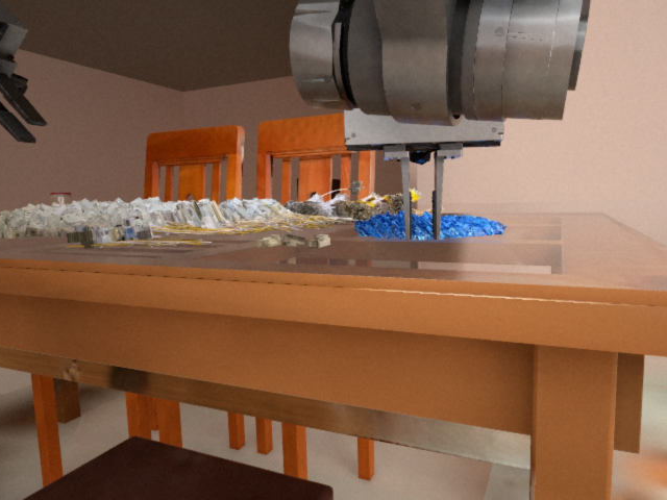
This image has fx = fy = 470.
- What's the depth to pixel (300, 474)? I need it in mm. Digits only.
= 996
- Tell me the distance between the camera and the dining chair at (198, 153). I need it in mm. Digits only.
= 1582
- how far apart pixel (321, 2) and the dining chair at (198, 153)
I need it in mm. Digits only.
= 1418
- What's the range from the camera to pixel (496, 61)? I need it in mm. Digits only.
= 212
